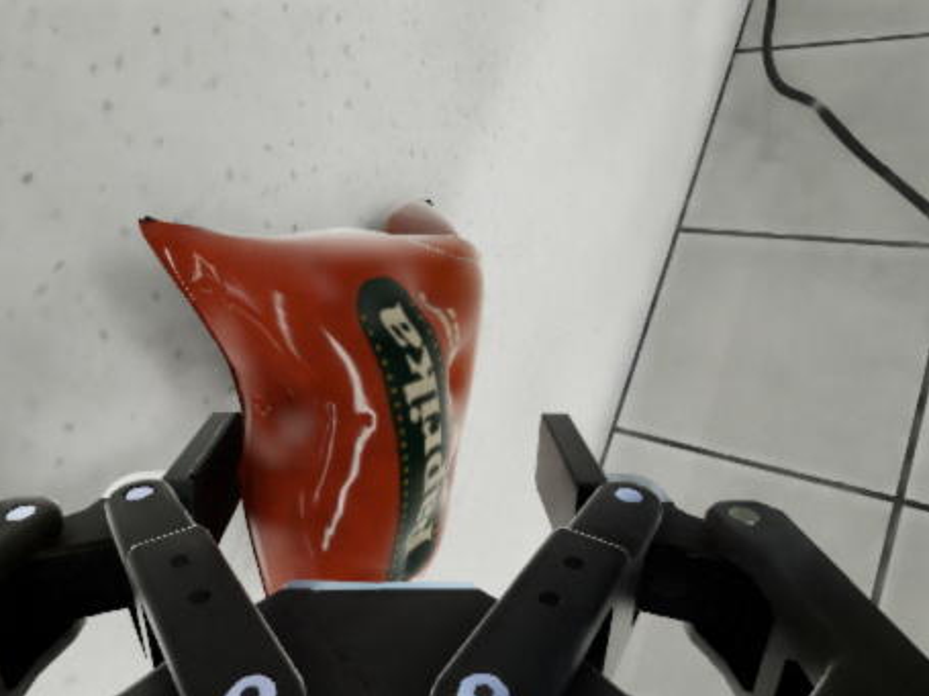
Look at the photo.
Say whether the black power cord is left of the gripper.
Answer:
Nope.
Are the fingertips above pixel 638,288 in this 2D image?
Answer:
Nope.
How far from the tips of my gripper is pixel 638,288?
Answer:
About 0.406 m from pixel 638,288.
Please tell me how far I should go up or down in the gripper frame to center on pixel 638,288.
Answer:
Go 0.039 m down.
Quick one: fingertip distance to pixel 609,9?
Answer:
0.312 m from the fingertips.
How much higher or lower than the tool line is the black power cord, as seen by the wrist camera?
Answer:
Move 0.035 m up.
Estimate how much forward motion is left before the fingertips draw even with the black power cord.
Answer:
0.272 m along the approach axis.
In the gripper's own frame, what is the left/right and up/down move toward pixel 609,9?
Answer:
It's 0.119 m right and 0.146 m up in the gripper's frame.
